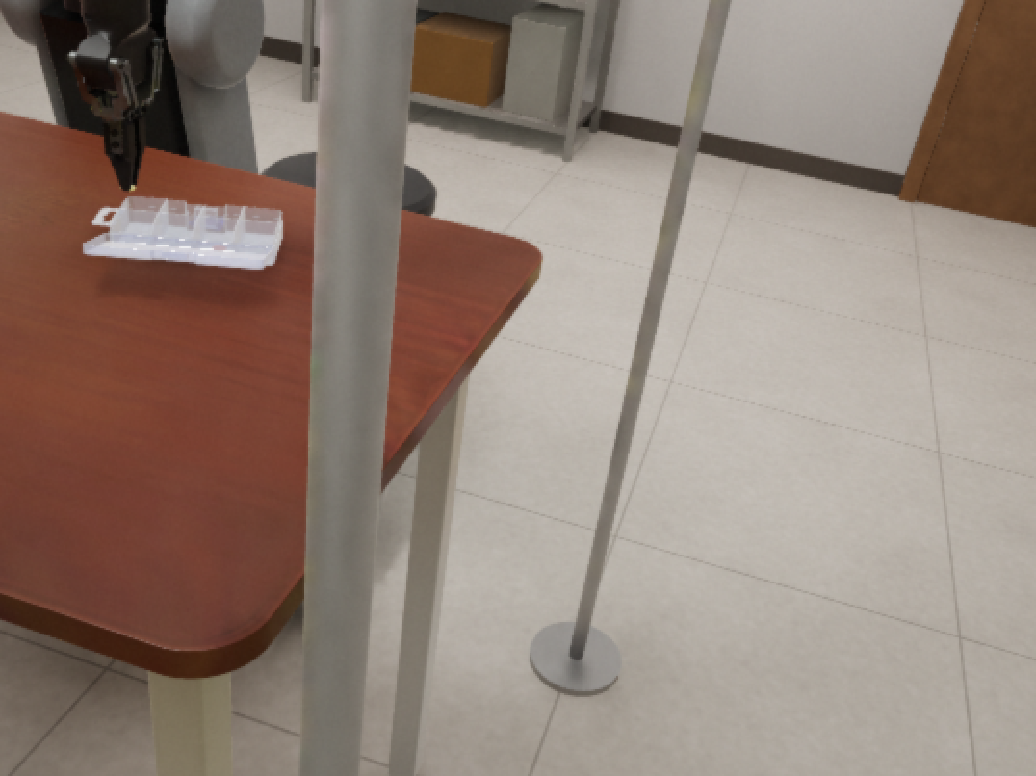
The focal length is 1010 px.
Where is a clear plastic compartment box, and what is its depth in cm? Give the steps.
Position in the image: (145, 233)
Endpoints: (92, 224), (280, 240)
Size in the image = sqrt((280 - 92)^2 + (240 - 224)^2) = 189 px
Real size ≈ 15.7 cm
Distance = focal length * real size / size in the image = 1010 * 15.7 / 189 = 83.9 cm
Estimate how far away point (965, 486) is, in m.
2.110
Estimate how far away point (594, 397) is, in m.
2.209
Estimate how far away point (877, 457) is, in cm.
215.9
